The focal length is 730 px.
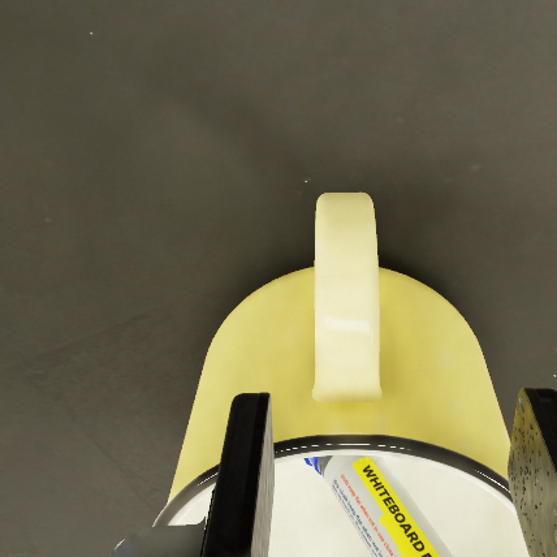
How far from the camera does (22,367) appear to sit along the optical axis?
9.89 inches

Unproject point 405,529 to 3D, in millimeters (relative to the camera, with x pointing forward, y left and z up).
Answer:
(177, -31, -61)

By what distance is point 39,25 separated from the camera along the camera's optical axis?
0.625ft

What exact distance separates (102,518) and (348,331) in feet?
0.613

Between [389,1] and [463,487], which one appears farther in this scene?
[463,487]

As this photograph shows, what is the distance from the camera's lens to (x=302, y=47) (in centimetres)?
18.9

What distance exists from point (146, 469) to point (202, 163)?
12.5cm

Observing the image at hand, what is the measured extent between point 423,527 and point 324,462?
0.112ft

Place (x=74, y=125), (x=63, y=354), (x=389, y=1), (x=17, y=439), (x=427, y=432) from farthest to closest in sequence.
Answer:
(x=17, y=439), (x=63, y=354), (x=74, y=125), (x=389, y=1), (x=427, y=432)

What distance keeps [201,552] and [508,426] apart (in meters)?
0.181

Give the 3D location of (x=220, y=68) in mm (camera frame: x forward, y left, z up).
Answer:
(193, 15, 55)

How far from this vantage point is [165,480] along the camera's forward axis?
277 millimetres

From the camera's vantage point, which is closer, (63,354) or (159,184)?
(159,184)

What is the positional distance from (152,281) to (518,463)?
0.137 meters

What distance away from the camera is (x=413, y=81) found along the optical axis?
19.1 cm

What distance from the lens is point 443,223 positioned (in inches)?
8.36

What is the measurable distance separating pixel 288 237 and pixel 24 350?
98 millimetres

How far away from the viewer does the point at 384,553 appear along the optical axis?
0.177m

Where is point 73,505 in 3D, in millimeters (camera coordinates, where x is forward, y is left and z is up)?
(287, 78, -87)

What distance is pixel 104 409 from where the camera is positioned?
0.850ft

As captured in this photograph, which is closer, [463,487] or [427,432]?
[427,432]

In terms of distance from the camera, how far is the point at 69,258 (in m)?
0.227

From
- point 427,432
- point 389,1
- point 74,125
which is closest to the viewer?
point 427,432
